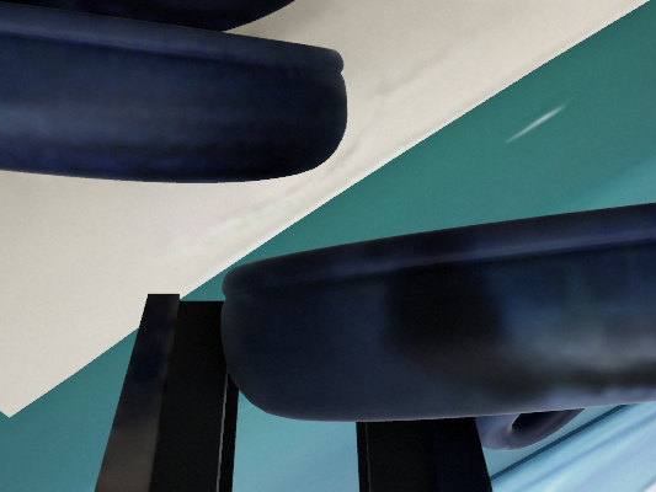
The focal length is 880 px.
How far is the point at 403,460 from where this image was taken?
0.106 m

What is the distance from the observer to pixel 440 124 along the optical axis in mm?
256

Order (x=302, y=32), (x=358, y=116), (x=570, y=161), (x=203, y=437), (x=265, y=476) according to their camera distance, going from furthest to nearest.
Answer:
(x=265, y=476) > (x=570, y=161) > (x=358, y=116) > (x=302, y=32) > (x=203, y=437)

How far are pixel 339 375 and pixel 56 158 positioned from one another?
0.050 m

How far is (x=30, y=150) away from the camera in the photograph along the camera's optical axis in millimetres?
113

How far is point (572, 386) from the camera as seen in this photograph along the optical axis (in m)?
0.087

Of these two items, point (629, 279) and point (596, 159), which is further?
point (596, 159)

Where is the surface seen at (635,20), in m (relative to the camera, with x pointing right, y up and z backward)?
(0.095, 0.070, -0.273)

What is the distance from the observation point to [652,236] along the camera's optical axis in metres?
0.086

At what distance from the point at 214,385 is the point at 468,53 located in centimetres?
15.4

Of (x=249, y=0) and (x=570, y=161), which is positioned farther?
(x=570, y=161)

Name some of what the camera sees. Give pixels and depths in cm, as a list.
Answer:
- ear cushion (208,127): 12.2 cm

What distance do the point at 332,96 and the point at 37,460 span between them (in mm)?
234

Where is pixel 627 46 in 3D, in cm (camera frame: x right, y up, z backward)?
(9.5, 6.3, -28.1)

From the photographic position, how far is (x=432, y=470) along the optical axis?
10.5 cm

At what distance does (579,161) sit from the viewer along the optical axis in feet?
1.056

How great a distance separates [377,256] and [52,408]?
0.790ft

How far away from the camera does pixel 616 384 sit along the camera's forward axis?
0.087 metres
